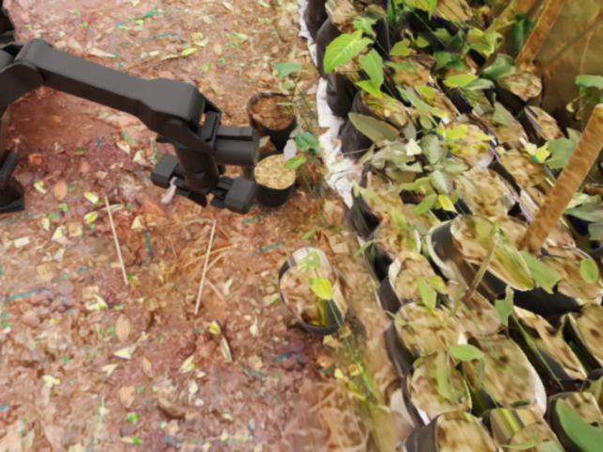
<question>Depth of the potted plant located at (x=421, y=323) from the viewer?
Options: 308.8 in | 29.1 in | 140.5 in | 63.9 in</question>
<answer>29.1 in</answer>
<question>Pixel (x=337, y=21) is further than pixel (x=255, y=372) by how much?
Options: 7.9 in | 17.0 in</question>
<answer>7.9 in</answer>
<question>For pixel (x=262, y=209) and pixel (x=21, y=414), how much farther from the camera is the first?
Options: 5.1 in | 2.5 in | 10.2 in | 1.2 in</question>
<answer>10.2 in</answer>
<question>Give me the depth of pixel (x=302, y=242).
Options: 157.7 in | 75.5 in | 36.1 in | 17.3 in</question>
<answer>36.1 in</answer>
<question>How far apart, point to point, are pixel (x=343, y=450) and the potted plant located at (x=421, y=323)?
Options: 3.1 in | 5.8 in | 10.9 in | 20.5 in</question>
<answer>10.9 in</answer>
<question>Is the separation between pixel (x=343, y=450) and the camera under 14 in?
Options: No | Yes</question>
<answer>No</answer>
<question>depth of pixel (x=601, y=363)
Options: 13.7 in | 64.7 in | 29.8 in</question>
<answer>29.8 in</answer>
